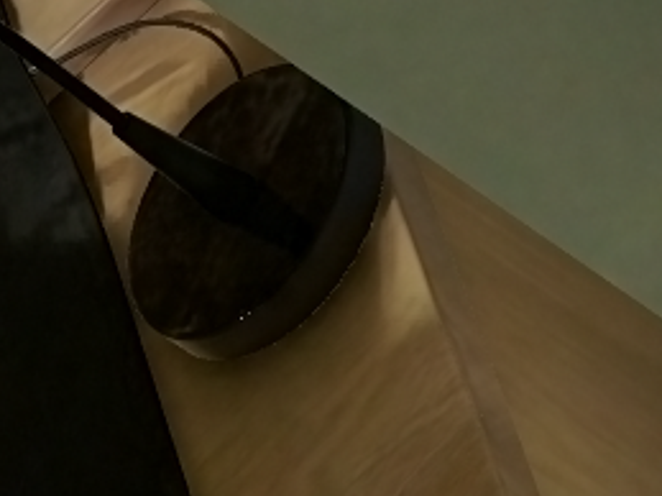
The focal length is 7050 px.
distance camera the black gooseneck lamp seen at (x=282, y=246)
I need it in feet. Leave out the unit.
8.8

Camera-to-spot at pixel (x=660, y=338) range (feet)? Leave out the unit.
9.4

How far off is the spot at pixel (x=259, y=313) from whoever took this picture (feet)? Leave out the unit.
8.8

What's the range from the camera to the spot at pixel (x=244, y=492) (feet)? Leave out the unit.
8.7

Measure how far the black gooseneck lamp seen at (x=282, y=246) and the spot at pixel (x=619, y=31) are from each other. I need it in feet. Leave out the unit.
3.4

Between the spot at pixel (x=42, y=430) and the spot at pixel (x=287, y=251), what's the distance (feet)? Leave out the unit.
0.5

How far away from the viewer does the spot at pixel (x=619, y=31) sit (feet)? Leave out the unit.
5.5

